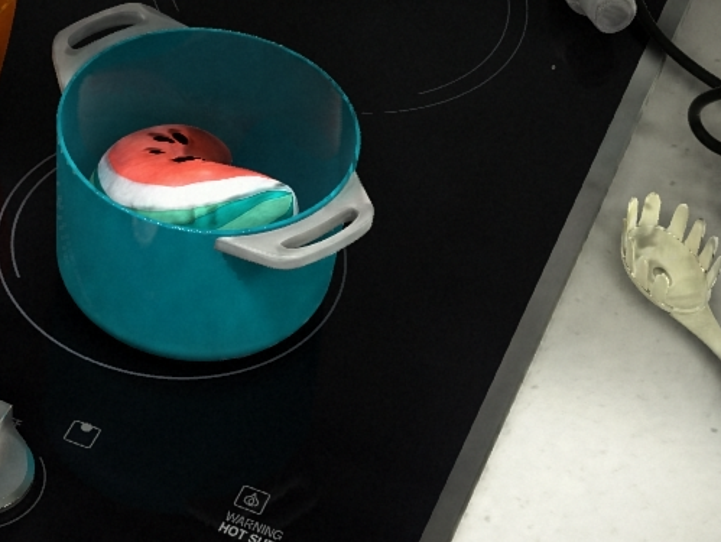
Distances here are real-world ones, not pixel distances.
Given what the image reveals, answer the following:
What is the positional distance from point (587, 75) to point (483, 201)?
102 millimetres

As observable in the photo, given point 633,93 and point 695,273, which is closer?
point 695,273

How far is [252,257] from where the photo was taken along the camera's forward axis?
79.7 centimetres

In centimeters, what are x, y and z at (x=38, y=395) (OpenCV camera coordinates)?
(-12.1, 4.7, 84.0)

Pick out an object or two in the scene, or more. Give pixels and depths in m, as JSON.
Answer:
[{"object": "teal pot", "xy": [247, 109], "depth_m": 0.899}]

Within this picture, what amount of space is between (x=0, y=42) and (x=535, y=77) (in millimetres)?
252

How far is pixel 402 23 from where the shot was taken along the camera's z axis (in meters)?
1.022

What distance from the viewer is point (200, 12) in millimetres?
1009

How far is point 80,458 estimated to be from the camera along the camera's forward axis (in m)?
0.821

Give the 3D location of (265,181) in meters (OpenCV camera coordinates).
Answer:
(-0.034, -0.032, 0.806)

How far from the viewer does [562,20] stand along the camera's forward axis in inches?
40.88

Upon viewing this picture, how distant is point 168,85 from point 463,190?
0.139 meters

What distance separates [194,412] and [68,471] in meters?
0.055

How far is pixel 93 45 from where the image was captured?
0.861 metres

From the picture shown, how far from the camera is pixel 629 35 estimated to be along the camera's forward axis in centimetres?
103.7

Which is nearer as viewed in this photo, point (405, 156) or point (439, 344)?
point (439, 344)

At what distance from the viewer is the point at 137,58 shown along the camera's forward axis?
87.3 cm

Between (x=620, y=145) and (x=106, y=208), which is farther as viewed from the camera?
(x=620, y=145)
